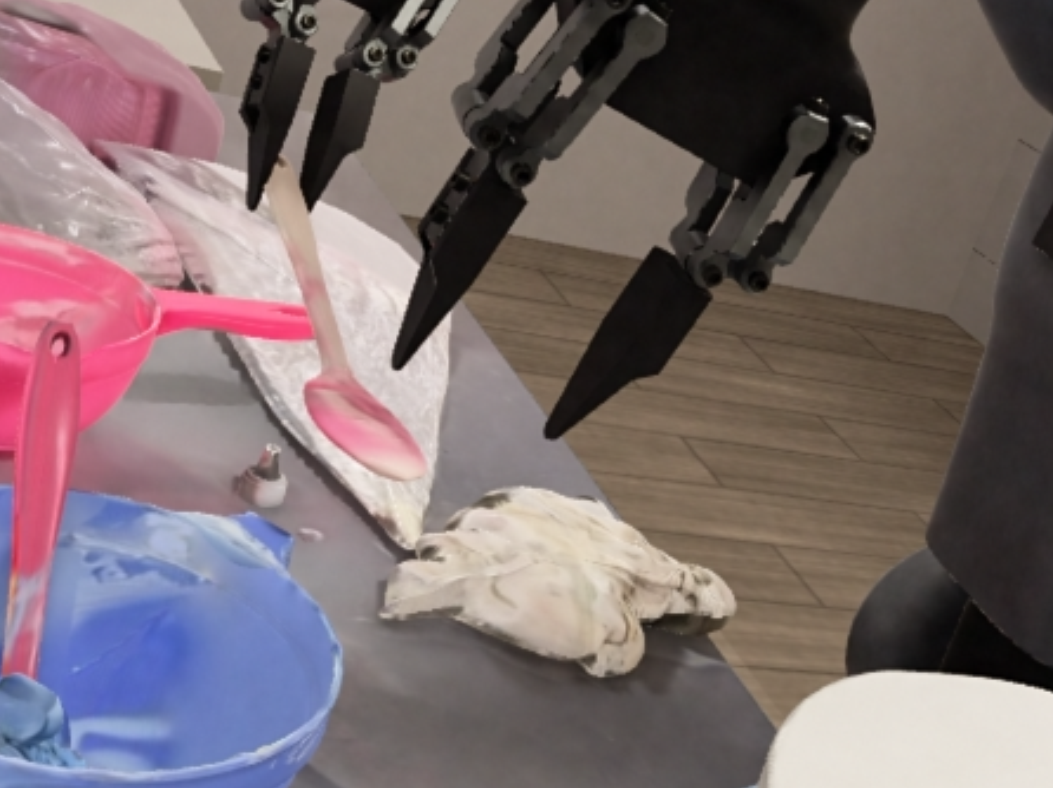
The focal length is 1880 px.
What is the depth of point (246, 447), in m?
1.091
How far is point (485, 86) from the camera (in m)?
0.461
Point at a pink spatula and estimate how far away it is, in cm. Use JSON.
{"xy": [8, 708], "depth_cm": 69.0}
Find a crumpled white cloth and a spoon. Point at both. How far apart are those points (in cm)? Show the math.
Crumpled white cloth: pixel (572, 567), depth ≈ 100.8 cm
Spoon: pixel (381, 444), depth ≈ 52.6 cm
Offset across the image ≈ 7.9 cm
Depth offset = 100.8 - 52.6 = 48.2 cm
Total distance = sqrt(offset across the image^2 + depth offset^2) = sqrt(7.9^2 + 48.2^2) = 48.8 cm
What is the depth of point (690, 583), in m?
1.031
